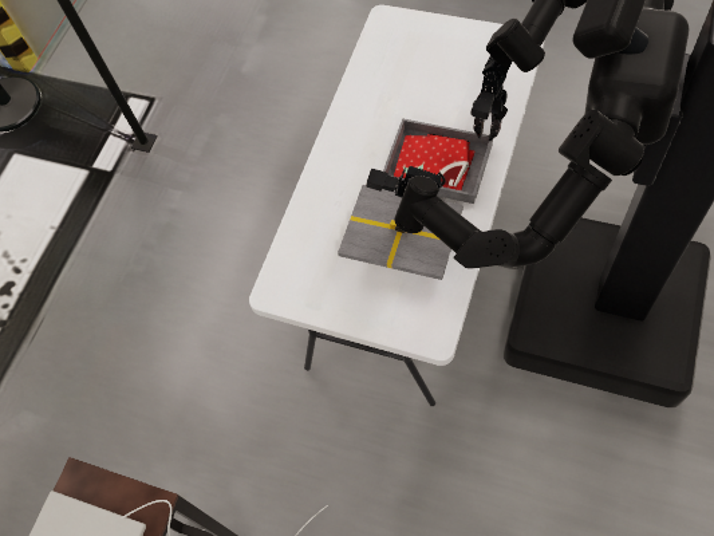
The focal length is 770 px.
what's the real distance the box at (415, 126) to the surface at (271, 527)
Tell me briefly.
~1.42m
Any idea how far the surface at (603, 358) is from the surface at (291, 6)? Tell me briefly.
About 2.29m.
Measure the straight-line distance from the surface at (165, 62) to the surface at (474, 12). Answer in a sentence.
They're about 1.49m apart.
